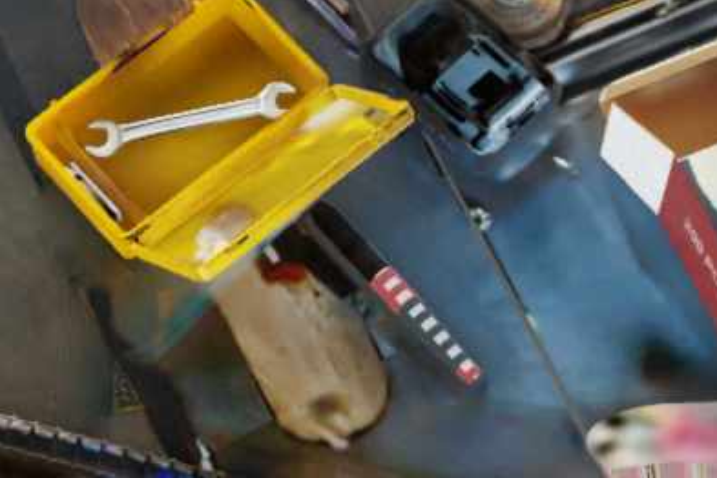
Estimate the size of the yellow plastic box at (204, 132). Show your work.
Actual size ~ 18.1 cm
Edges: (91, 221), (306, 53)
Size in the image = sqrt((306 - 91)**2 + (221 - 53)**2) = 273 px
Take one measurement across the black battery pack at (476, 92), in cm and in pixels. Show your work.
Actual size ~ 11.9 cm
Edges: (393, 14), (526, 138)
Size in the image = sqrt((526 - 393)**2 + (138 - 14)**2) = 182 px
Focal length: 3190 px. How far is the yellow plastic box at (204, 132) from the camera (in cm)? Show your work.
Distance = focal length * actual size / size in the image = 3190 * 18.1 / 273 = 211.5 cm
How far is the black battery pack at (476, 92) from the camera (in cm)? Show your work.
Distance = focal length * actual size / size in the image = 3190 * 11.9 / 182 = 208.6 cm
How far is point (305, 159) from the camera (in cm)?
200.8
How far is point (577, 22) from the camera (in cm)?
212.0
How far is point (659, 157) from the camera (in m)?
2.004
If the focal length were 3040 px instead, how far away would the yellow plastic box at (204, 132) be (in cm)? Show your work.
Distance = focal length * actual size / size in the image = 3040 * 18.1 / 273 = 201.6 cm
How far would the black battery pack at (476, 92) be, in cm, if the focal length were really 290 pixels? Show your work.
Distance = focal length * actual size / size in the image = 290 * 11.9 / 182 = 19.0 cm
